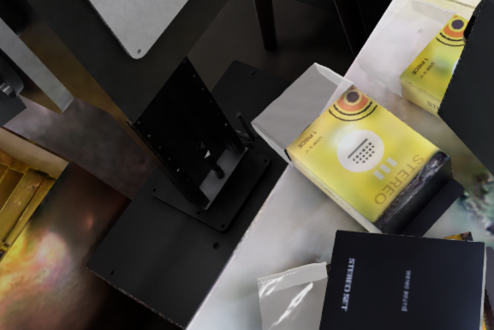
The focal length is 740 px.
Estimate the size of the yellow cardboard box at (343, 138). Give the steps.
Real span ≈ 28.4 cm
Edges: (285, 89), (438, 218)
Span in pixels = √((438 − 285)² + (218 − 89)²) = 200 px
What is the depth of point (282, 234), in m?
0.980
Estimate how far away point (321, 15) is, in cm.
211.8
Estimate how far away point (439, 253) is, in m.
0.815
